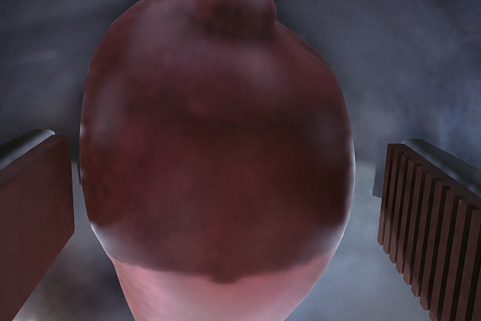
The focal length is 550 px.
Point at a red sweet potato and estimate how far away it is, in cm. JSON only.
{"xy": [201, 166], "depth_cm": 7.4}
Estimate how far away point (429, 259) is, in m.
0.080
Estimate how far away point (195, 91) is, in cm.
7.3
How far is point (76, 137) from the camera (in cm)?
12.1
